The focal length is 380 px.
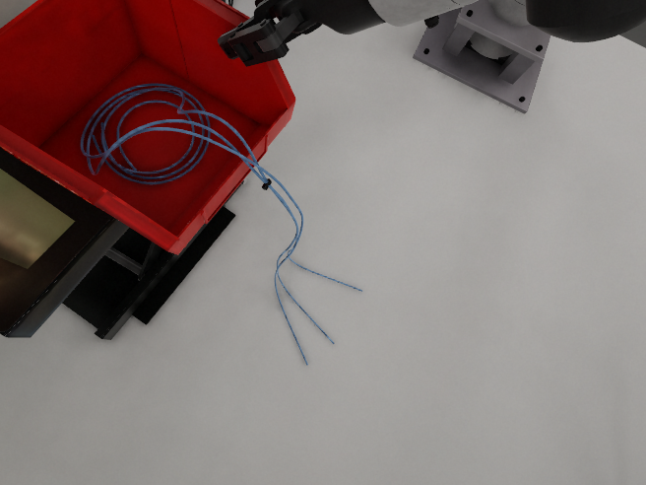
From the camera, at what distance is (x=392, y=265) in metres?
0.783

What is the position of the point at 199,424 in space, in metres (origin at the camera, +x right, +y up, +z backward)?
(-0.211, -0.308, -0.643)

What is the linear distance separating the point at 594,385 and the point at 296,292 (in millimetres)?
638

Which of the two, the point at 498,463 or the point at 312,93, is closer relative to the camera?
the point at 498,463

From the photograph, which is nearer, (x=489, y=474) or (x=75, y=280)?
(x=75, y=280)

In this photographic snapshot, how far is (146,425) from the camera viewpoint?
628 millimetres

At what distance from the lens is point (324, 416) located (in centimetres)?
68.2

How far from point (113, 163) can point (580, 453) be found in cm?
94.4

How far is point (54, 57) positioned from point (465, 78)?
34.73 inches

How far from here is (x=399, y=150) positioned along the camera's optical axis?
0.864 metres

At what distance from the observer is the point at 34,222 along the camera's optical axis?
1.318 feet

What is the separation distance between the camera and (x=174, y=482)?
0.614 meters

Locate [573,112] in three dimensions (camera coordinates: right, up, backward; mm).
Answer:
(656, 340, -990)

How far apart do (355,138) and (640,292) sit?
73.3cm

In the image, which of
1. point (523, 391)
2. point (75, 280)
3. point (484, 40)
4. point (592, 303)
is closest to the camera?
point (75, 280)

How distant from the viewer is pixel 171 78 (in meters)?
0.468

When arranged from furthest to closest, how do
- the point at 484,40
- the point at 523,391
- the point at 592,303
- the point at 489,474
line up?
the point at 484,40 → the point at 592,303 → the point at 523,391 → the point at 489,474

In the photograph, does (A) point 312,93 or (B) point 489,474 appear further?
(A) point 312,93

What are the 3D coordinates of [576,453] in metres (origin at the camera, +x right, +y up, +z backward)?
(0.486, -0.404, -0.745)

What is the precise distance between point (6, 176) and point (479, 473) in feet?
2.811

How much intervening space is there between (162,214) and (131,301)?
28.4 centimetres

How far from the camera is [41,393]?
2.012 ft

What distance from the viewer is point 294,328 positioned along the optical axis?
714 mm
